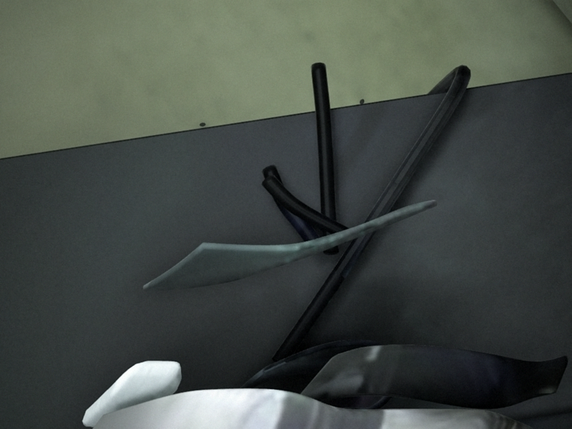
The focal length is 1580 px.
(1) Compared with the spot at (542, 410), is the spot at (243, 76) farther from the camera? Reply YES or NO.
Solution: YES
(2) Is it more than 97 centimeters from the camera to the spot at (442, 147)? Reply YES or NO.
Solution: NO
(3) Which is farther from the spot the photo was taken from, the spot at (352, 101) or the spot at (511, 104)? Tell me briefly.
Solution: Farther: the spot at (352, 101)
(4) Find the distance between the spot at (117, 70) and the camera. Use cm. Answer in a sentence.
Solution: That's 174.5 centimeters.
